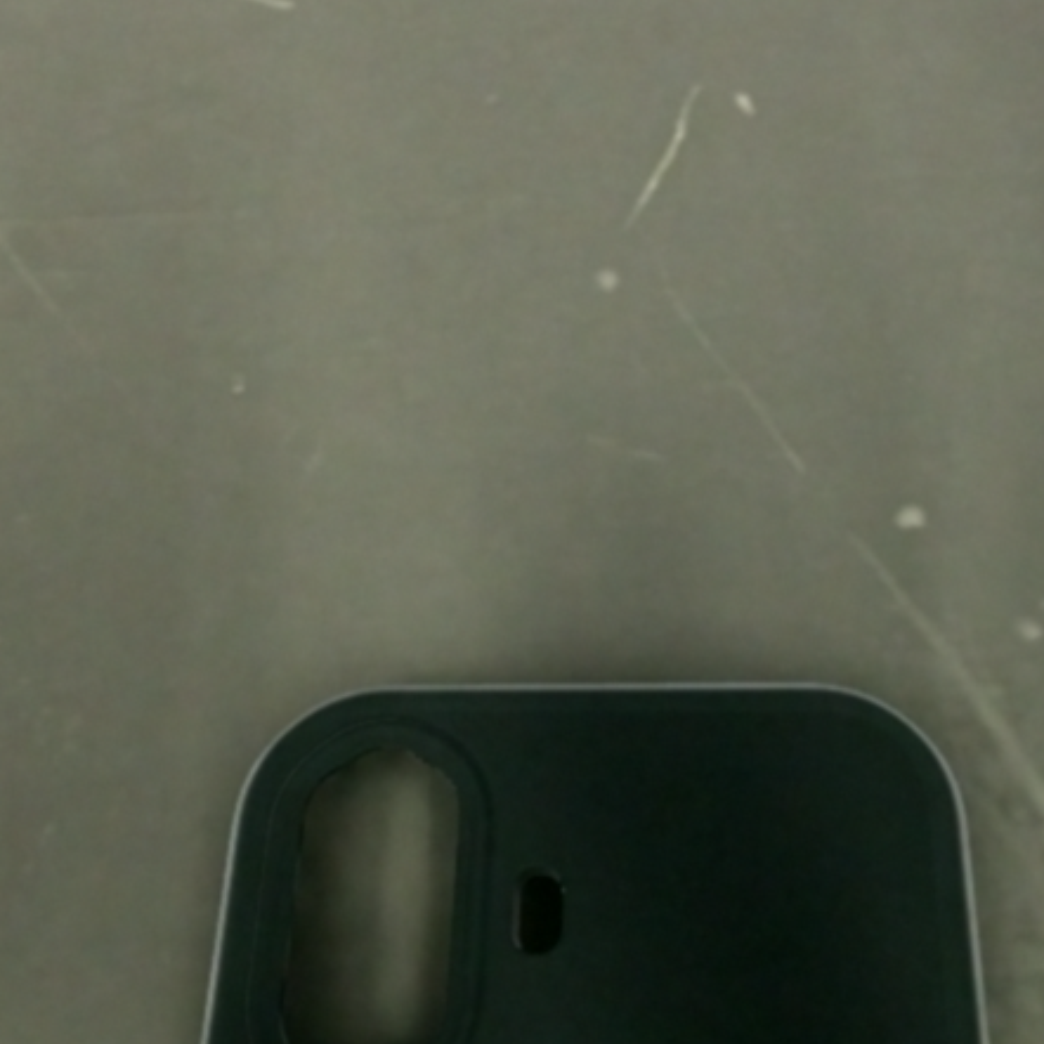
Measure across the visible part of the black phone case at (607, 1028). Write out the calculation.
Actual size ≈ 7.5 cm
Opposite edges: (203, 1028), (987, 1028)
Apparent size = 987 − 203 = 784 px
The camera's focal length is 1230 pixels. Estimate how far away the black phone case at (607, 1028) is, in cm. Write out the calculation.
Distance from the camera = focal length × actual size ÷ apparent size = 1230 × 7.5 ÷ 784 = 11.8 cm
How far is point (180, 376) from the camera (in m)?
0.165
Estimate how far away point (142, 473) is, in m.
0.159
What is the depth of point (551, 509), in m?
0.156
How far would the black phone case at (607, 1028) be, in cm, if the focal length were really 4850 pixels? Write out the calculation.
Distance from the camera = focal length × actual size ÷ apparent size = 4850 × 7.5 ÷ 784 = 46.4 cm
